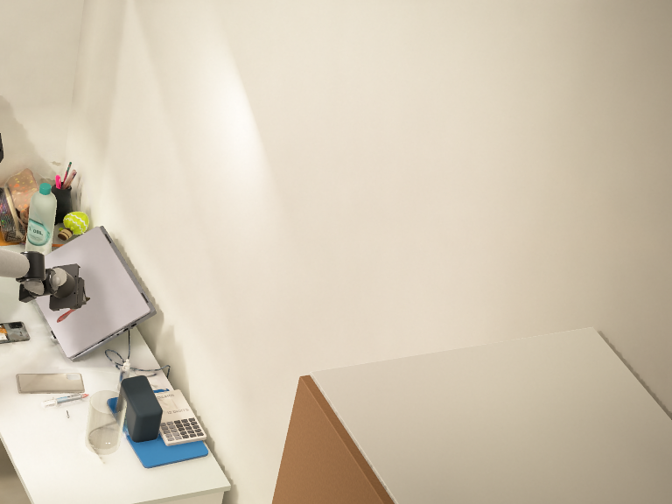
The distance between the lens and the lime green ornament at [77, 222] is 5.00 m.
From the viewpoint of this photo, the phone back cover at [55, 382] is 4.53 m away.
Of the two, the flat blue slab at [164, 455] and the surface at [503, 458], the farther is the flat blue slab at [164, 455].
